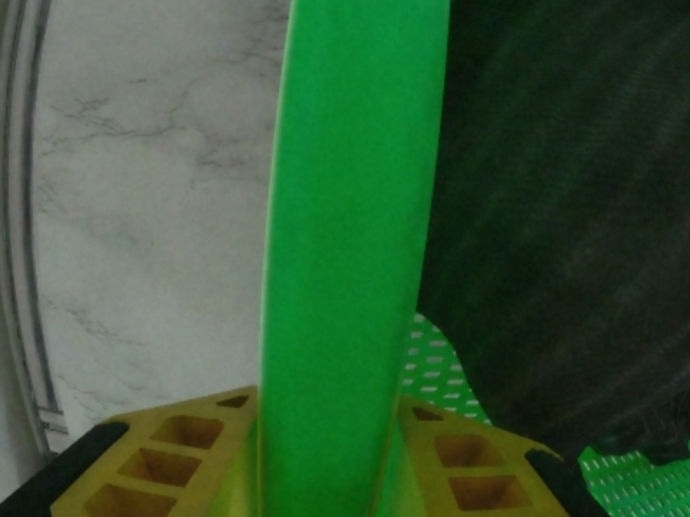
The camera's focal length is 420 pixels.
Question: Please report the distance between the lens and the surface at [138, 25].
Answer: Around 15.8 cm

Question: Distance of the surface at [611, 38] from the lens?
Answer: Around 7.5 cm

Question: The surface at [293, 351] or the surface at [506, 140], farther from camera?
Answer: The surface at [506, 140]

